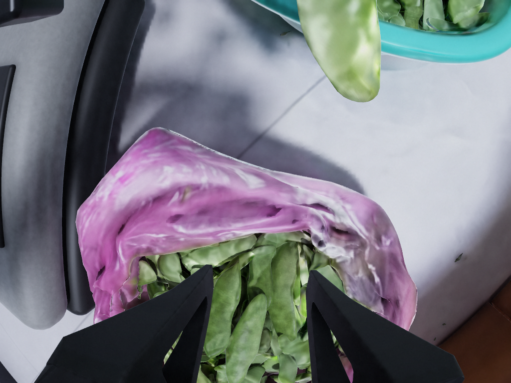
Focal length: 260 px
[INFO] fingertip-to-green pod at (287, 276) distance: 0.171 metres
[INFO] alignment offset from the gripper's centerline to pixel (250, 4): Left by 0.022 metres; up by 0.212 metres
[INFO] wrist-cam vertical offset from the gripper axis to pixel (149, 119): Up by 0.042 metres
[INFO] pixel (149, 119) depth: 0.359 metres
